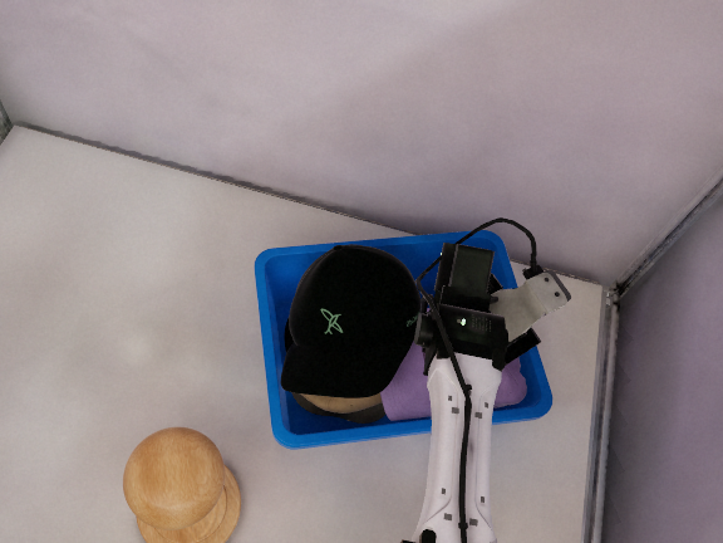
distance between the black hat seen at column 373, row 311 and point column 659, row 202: 49.4 cm
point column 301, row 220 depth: 122.5 cm
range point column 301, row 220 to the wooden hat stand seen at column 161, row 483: 57.5 cm
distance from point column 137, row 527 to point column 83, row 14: 76.1 cm
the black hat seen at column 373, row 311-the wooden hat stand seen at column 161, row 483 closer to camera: The wooden hat stand
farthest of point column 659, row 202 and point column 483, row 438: Point column 659, row 202
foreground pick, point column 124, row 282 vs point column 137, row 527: Point column 137, row 527
